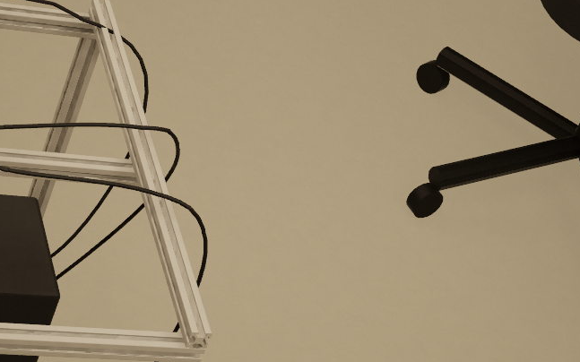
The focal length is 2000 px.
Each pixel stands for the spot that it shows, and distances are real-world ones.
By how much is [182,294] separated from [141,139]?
227 millimetres

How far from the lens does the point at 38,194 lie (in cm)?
229.3

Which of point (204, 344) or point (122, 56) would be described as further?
point (122, 56)

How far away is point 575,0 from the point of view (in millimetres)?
2977

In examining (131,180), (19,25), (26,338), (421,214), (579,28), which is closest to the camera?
(26,338)

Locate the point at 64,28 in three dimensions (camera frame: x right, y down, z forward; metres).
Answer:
(-0.241, -0.164, 2.147)

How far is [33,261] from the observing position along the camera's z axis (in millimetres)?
2154

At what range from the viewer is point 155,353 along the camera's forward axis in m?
1.810

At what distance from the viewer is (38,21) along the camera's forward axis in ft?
6.973

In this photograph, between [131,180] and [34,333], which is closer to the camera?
[34,333]

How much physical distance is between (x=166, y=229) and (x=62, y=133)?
394 millimetres

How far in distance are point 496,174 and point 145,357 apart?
1.544 meters

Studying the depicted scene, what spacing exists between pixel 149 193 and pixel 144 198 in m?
0.059

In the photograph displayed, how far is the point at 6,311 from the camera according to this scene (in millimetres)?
2121

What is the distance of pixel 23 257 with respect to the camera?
215.3 centimetres

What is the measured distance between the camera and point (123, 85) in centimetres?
204.6

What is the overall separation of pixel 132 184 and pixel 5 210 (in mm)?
268

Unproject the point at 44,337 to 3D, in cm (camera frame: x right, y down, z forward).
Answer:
(-21.6, 13.7, 175.8)

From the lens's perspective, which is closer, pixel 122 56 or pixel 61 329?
pixel 61 329

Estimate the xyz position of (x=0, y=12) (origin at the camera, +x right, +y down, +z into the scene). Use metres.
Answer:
(-0.305, -0.177, 2.106)

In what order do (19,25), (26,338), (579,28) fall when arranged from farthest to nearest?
1. (579,28)
2. (19,25)
3. (26,338)

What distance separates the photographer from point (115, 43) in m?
2.107

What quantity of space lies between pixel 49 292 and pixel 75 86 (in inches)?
9.26
